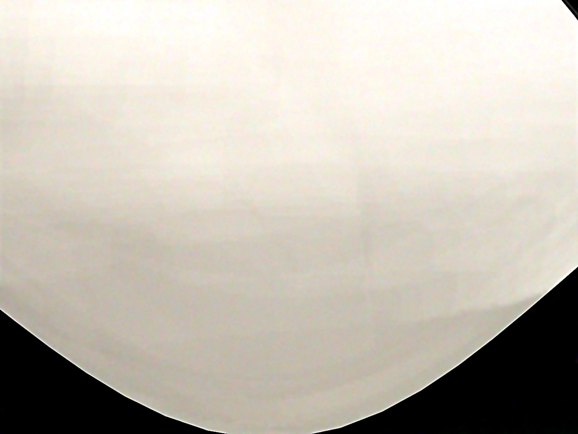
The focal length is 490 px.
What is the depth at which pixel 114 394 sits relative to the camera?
0.238ft

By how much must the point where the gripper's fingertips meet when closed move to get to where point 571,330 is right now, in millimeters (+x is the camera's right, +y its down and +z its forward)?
(43, 2, 2)

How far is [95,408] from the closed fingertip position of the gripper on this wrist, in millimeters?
31

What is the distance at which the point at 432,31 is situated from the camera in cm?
5.0

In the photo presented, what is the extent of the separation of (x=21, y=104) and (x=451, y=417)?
0.071 meters

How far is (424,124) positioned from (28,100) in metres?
0.042

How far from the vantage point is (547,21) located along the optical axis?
0.050 meters

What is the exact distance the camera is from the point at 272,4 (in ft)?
0.161

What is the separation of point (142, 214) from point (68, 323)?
0.017 metres

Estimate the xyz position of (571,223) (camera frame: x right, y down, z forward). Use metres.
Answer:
(0.032, 0.001, 0.056)

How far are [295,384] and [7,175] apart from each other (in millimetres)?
40

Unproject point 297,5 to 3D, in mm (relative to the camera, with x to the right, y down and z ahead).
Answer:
(1, -21, 49)

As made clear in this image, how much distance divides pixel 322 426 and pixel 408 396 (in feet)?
0.039

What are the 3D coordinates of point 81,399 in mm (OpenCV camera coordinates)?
(-31, 27, 73)

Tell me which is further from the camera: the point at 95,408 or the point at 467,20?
the point at 95,408

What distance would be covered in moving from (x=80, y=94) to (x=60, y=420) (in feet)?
0.165

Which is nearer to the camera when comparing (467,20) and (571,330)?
(467,20)

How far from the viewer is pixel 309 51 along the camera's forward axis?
0.164ft

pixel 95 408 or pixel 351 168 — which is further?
pixel 95 408

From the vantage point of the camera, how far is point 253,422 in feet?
0.203

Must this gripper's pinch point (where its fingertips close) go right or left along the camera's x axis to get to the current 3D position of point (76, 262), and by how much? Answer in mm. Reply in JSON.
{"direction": "left", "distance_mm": 23}

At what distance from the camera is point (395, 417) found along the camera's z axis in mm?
74

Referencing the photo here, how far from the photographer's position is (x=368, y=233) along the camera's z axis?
0.055m

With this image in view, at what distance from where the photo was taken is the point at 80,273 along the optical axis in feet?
0.182
